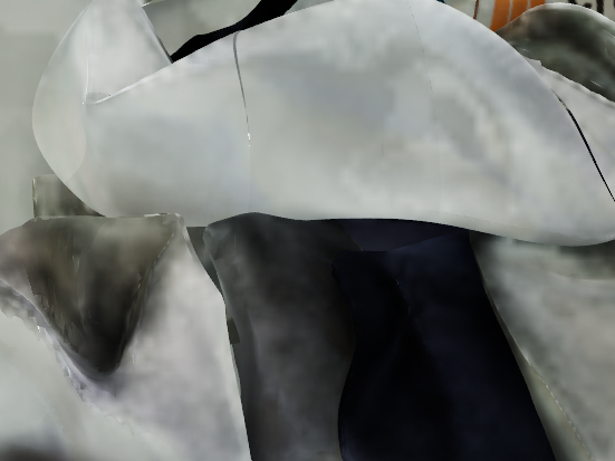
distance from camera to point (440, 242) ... 13 cm
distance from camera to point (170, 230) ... 12 cm
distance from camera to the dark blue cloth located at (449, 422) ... 10 cm
